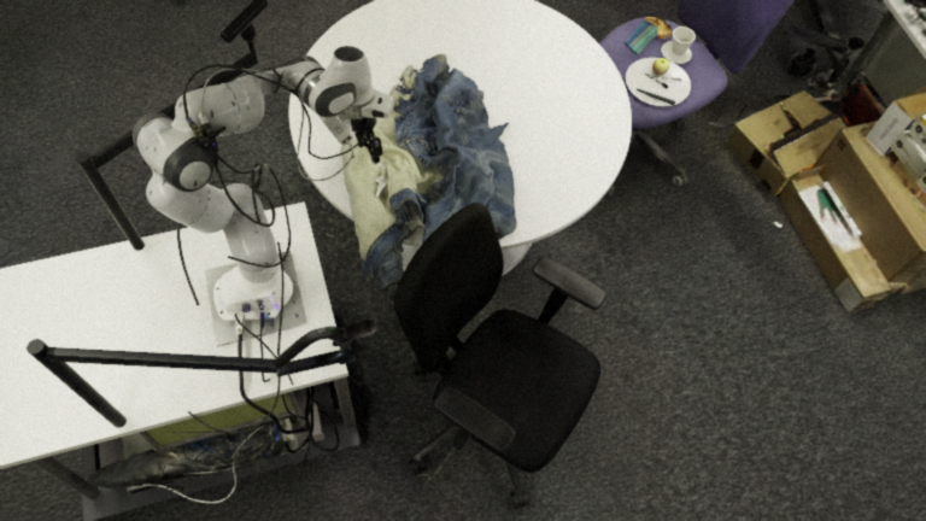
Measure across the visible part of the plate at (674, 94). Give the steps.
True size ≈ 26.1 cm
Opposite edges: (626, 82), (690, 82)
Size in pixels = 690 - 626 = 64 px
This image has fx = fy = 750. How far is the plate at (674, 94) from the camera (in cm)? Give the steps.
Depth = focal length × true size / size in pixels = 750 × 26.1 / 64 = 305.9 cm
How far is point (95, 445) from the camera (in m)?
2.645
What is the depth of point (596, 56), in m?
2.797
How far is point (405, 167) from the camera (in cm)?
239.5
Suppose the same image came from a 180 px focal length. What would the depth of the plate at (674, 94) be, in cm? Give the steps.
Depth = focal length × true size / size in pixels = 180 × 26.1 / 64 = 73.4 cm
